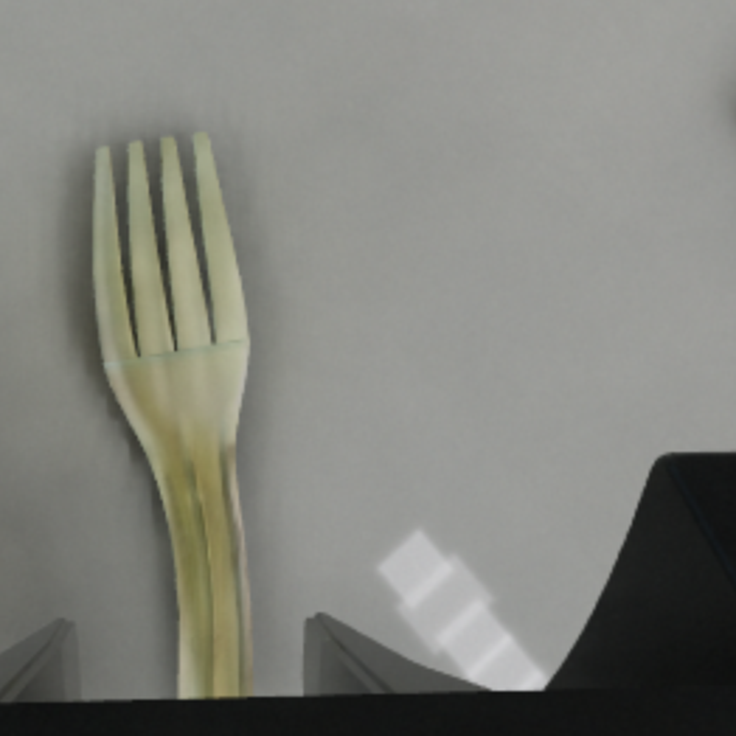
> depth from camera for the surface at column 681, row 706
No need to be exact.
4 cm
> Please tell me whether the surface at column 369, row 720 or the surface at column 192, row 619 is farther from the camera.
The surface at column 192, row 619
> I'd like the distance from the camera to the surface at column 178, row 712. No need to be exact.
4 cm
